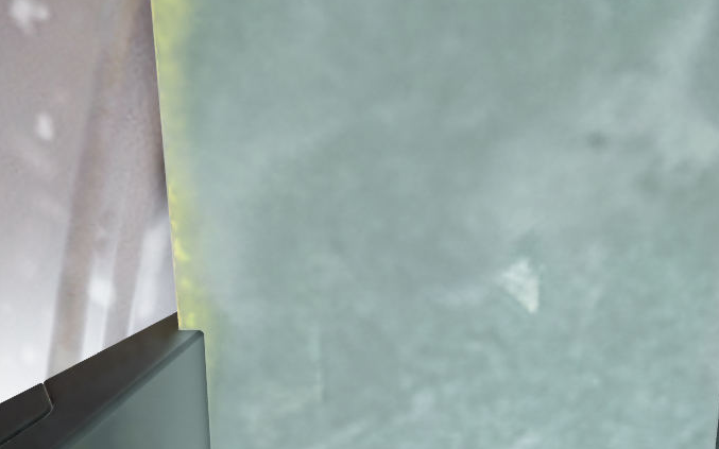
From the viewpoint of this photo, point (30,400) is 7.3 centimetres away.
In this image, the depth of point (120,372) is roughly 7.9 centimetres.
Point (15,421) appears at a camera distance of 6.8 centimetres.
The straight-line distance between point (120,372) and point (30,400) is 0.9 centimetres.
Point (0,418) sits 6.9 centimetres from the camera.
